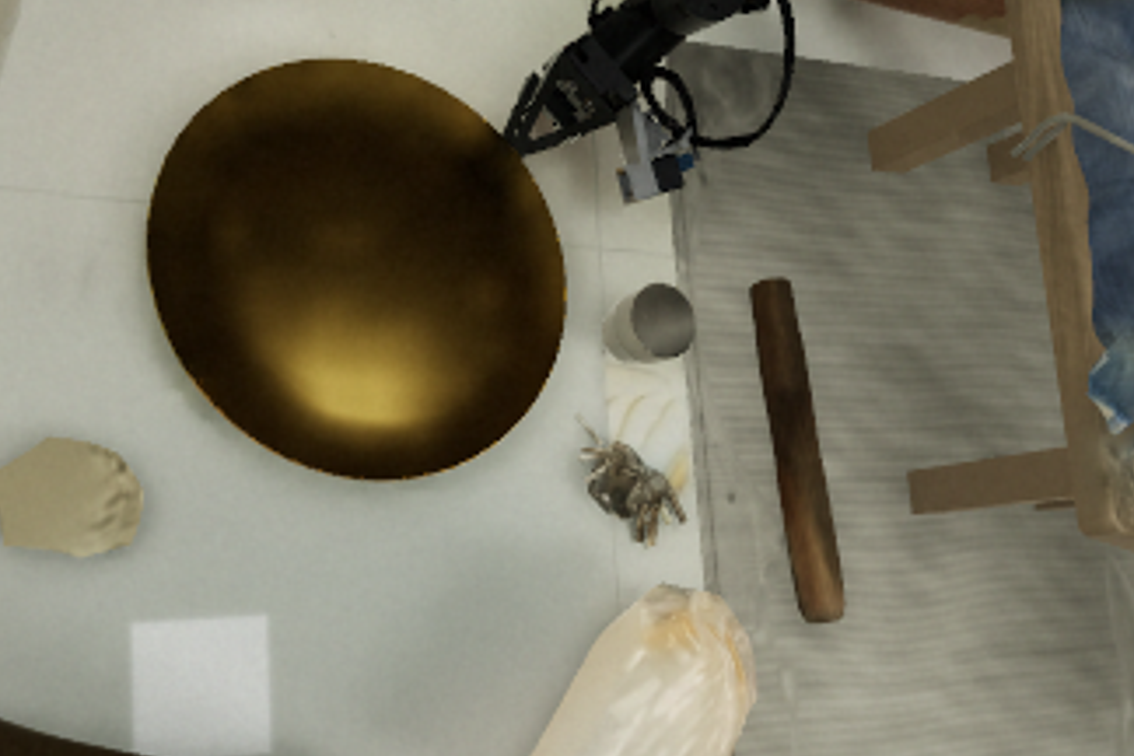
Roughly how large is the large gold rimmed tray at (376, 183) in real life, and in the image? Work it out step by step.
Actual size ≈ 33.1 cm
Opposite edges: (357, 60), (357, 479)
Size in pixels = 479 - 60 = 419 px
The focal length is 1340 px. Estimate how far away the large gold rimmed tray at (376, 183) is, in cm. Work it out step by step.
Depth = focal length × actual size / size in pixels = 1340 × 33.1 / 419 = 105.9 cm
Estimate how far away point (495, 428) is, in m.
1.039
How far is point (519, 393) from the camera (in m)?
1.051
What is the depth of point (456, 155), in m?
1.060
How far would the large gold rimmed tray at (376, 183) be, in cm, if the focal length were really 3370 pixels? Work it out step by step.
Depth = focal length × actual size / size in pixels = 3370 × 33.1 / 419 = 266.2 cm
